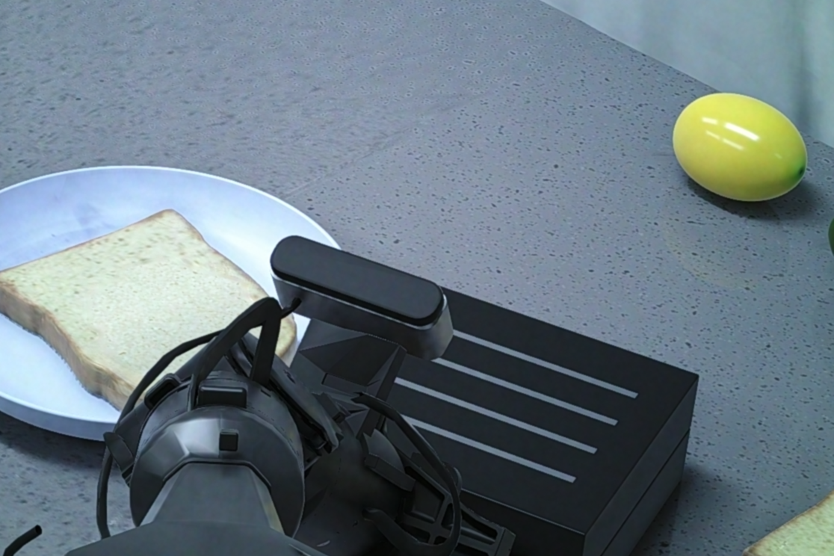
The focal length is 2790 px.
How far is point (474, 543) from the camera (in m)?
1.10
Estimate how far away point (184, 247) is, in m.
1.42
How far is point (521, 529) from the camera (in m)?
1.21
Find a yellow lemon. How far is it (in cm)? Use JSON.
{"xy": [733, 161], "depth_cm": 150.3}
